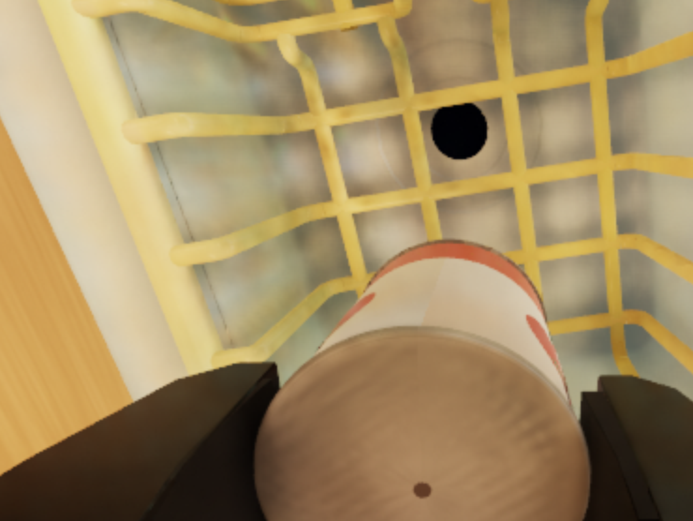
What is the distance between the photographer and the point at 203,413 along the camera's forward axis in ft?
0.23

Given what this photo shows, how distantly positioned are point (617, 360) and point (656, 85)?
83 mm

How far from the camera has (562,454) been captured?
0.06m

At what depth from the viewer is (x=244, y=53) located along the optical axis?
168 millimetres

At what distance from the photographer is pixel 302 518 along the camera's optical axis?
0.07 metres

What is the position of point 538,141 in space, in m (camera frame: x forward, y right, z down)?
(0.152, 0.060, -0.036)

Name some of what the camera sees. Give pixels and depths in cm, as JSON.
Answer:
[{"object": "container", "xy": [457, 349], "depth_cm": 6.1}]

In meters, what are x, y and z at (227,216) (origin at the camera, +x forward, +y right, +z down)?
(0.147, -0.026, -0.010)

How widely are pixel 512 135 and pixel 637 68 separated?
0.123ft

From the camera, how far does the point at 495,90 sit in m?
0.14

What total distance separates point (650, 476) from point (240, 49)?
0.517 feet

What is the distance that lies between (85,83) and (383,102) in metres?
0.07

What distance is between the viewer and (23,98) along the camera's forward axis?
130mm

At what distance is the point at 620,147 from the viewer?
0.14 meters

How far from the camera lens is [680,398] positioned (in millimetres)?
60
